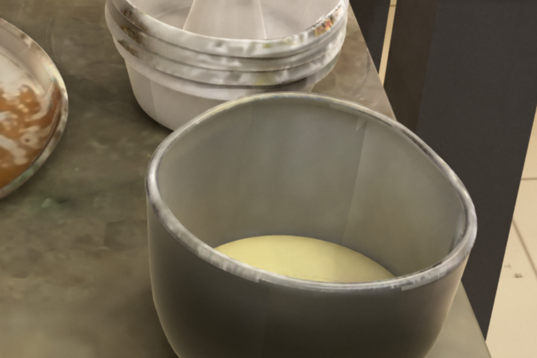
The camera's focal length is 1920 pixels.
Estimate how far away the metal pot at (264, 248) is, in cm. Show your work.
Real size ≈ 21.6 cm
Opposite edges: (147, 224), (476, 224)
Apparent size = 476 − 147 = 329 px
Depth = focal length × real size / apparent size = 1920 × 21.6 / 329 = 126.1 cm
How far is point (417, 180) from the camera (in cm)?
135.2
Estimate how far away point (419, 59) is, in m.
2.091
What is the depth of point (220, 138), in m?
1.353
